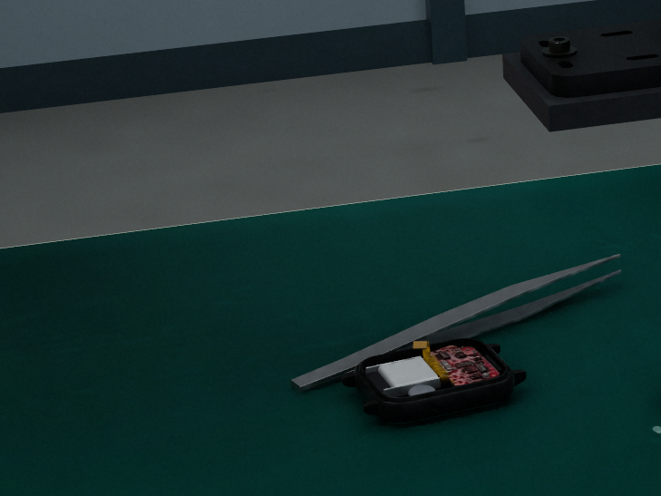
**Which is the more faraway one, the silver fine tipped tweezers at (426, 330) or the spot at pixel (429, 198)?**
the spot at pixel (429, 198)

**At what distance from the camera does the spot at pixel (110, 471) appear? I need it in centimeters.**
60.9 cm

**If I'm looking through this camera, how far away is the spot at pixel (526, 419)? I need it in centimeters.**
62.0 cm

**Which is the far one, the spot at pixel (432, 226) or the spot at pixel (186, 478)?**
the spot at pixel (432, 226)

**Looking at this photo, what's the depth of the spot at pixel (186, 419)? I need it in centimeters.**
63.8 cm

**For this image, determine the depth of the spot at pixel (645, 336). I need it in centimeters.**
66.9 cm

